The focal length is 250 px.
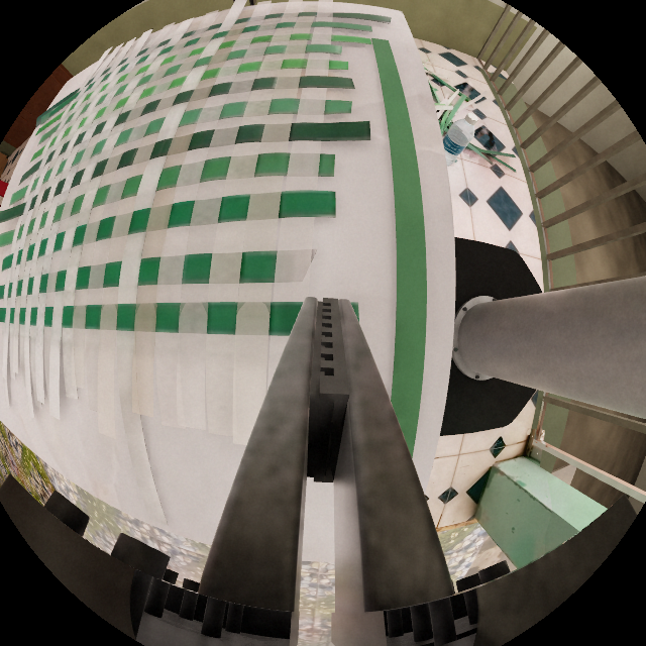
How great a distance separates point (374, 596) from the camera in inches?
0.42

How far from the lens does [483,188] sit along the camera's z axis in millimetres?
615

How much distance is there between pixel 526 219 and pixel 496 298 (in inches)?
14.61

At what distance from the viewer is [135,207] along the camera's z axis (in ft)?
0.412

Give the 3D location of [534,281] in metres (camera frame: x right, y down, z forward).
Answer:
(0.625, -0.124, 0.562)

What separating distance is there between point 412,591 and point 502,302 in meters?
0.556

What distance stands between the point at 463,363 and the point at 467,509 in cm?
55.5

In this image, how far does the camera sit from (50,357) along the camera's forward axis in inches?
4.68

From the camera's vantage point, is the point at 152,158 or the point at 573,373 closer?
the point at 152,158

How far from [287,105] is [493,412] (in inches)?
29.77

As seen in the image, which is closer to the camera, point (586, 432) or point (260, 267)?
point (260, 267)

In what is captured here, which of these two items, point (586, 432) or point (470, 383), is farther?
point (586, 432)

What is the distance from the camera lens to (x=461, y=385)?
1.820 feet

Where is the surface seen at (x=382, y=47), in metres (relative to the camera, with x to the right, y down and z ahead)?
(0.055, -0.256, 0.131)

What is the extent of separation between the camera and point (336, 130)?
0.126 m

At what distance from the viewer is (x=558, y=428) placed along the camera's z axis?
60.4 cm

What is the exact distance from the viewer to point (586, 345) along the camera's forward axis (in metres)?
0.189
